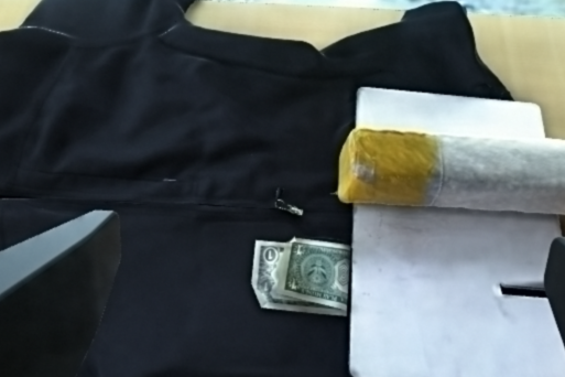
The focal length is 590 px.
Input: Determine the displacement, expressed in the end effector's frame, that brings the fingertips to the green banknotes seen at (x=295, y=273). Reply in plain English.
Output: Using the gripper's own axes, the move from the fingertips to the green banknotes seen at (x=295, y=273) is 1.2 cm to the left, 24.3 cm down and 36.3 cm forward.
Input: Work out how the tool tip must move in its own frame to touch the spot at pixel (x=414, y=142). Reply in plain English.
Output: The TCP reaches the spot at pixel (x=414, y=142) after a tool-frame translation of 9.5 cm to the right, 13.6 cm down and 41.6 cm forward.
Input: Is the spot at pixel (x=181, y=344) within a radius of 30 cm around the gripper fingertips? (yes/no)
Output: no
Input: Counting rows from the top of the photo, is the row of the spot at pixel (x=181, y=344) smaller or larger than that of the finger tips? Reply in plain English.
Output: The row number is larger for the spot at pixel (x=181, y=344).
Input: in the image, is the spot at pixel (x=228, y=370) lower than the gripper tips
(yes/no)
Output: Yes.
